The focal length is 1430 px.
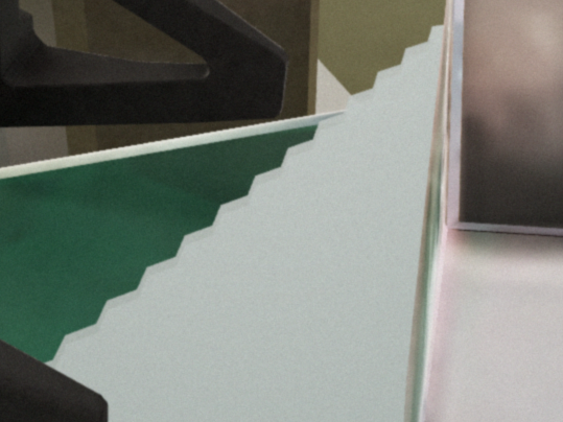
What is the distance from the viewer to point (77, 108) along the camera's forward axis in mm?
289

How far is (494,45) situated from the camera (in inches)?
6.98

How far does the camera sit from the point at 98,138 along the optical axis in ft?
1.996

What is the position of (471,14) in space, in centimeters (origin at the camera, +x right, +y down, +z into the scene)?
(2.4, -2.5, 18.3)

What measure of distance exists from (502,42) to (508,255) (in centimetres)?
3.7

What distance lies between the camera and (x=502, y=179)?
0.158 metres

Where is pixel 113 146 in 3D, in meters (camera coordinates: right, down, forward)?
(-0.072, -0.028, 0.615)

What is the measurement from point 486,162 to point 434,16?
1.616 m

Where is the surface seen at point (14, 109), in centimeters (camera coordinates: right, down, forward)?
(-5.5, -2.1, 29.5)

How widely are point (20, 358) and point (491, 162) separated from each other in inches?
2.92

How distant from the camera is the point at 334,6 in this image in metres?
1.764

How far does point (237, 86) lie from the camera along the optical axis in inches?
10.68

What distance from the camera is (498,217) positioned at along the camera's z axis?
0.502 ft

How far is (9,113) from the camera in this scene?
29.6 centimetres

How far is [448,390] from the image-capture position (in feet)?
0.544
